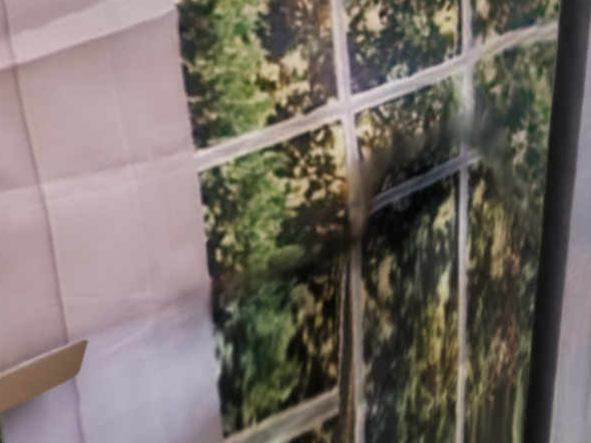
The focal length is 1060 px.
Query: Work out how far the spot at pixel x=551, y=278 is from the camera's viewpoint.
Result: About 0.86 metres
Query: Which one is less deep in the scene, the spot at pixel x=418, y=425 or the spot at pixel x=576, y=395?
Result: The spot at pixel x=418, y=425
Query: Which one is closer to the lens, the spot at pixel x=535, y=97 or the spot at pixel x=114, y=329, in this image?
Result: The spot at pixel x=114, y=329
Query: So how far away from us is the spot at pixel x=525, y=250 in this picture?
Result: About 0.96 metres
